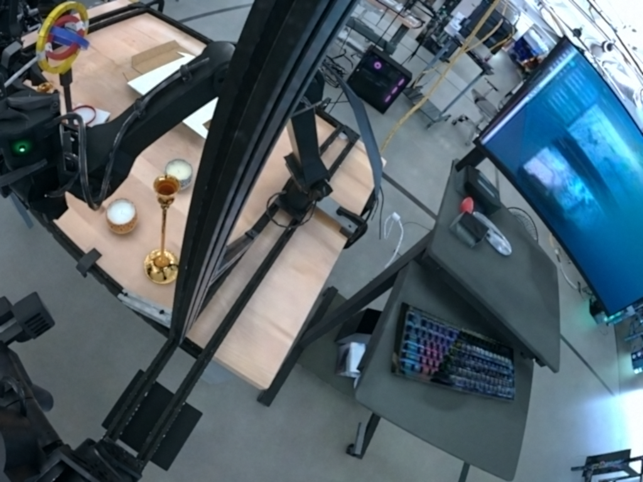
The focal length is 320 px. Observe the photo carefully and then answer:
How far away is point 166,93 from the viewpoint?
26.1 cm

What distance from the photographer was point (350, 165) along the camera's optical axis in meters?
0.872

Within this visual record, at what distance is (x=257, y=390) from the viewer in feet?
4.091

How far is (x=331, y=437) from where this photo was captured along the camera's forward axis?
127.4 cm

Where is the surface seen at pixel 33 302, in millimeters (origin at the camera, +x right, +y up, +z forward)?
(-269, -57, 208)

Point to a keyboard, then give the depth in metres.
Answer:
(429, 354), 0.628 metres

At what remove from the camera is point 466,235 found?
69.5cm

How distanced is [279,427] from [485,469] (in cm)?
89.6

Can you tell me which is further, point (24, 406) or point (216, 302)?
point (216, 302)

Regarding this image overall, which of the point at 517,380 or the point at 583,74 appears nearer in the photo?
the point at 583,74

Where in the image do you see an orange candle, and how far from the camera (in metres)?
[118,209], 0.490 metres

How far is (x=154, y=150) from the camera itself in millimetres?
609

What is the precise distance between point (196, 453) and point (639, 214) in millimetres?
1682

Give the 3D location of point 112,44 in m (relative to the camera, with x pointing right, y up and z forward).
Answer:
(-0.634, 0.594, 0.691)

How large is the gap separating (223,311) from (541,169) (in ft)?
2.684

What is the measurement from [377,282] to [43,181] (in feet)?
2.732

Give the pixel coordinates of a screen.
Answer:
[534,134]

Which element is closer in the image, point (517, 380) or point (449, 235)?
point (449, 235)

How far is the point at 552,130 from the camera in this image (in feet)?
2.000

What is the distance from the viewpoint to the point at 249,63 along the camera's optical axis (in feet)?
0.316

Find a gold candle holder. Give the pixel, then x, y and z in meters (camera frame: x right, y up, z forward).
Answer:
(167, 184), at (-0.181, 0.066, 0.344)
